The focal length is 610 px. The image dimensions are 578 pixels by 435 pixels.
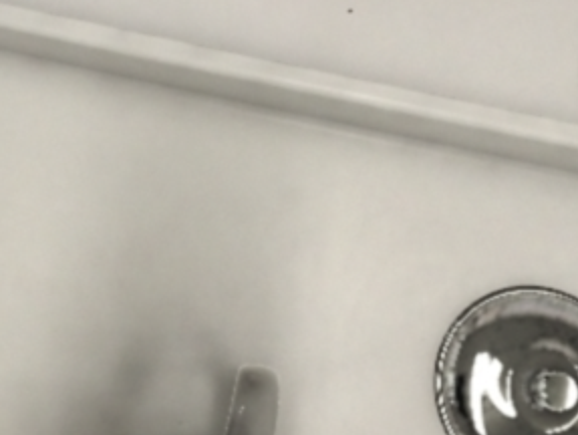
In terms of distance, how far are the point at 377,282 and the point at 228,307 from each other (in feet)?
0.237

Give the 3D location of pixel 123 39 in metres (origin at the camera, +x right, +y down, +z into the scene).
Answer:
(-0.079, -0.084, 0.284)

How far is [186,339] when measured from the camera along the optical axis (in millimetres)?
282

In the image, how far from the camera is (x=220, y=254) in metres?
0.293

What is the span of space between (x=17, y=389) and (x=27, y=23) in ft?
0.562

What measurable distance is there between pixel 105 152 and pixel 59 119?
2.9 cm

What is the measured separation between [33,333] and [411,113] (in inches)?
8.04

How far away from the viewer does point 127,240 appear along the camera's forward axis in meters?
0.289

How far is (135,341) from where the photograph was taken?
279 millimetres

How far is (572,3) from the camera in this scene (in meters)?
0.347

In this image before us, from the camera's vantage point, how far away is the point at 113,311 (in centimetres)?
28.1

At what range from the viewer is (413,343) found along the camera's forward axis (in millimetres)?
294

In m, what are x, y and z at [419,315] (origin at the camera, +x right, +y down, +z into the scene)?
(0.061, 0.047, 0.297)

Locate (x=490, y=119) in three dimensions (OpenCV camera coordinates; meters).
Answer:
(0.091, -0.045, 0.294)

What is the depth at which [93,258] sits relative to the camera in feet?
0.936

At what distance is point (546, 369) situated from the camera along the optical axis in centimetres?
28.7

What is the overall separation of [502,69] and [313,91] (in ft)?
0.364
